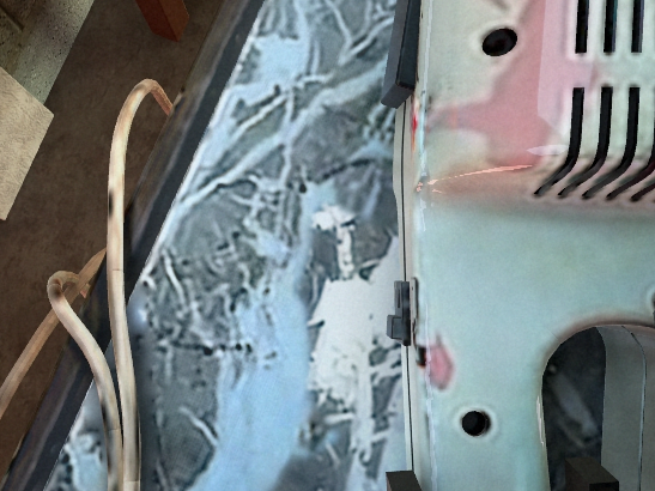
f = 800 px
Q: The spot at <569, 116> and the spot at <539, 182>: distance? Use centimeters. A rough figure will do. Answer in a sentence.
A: In the real scene, the spot at <569, 116> and the spot at <539, 182> are separated by 2 centimetres, point to point.
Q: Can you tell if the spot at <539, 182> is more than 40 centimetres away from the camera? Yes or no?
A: No.
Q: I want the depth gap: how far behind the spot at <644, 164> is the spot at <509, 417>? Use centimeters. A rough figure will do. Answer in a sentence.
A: Compared with the spot at <644, 164>, the spot at <509, 417> is farther from the lens by 3 centimetres.
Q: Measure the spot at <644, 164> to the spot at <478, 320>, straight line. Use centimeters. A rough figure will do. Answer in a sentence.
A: In the real scene, the spot at <644, 164> and the spot at <478, 320> are separated by 5 centimetres, point to point.
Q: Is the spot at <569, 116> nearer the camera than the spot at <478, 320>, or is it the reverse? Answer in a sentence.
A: Checking the spot at <569, 116> against the spot at <478, 320>, the one with less depth is the spot at <569, 116>.
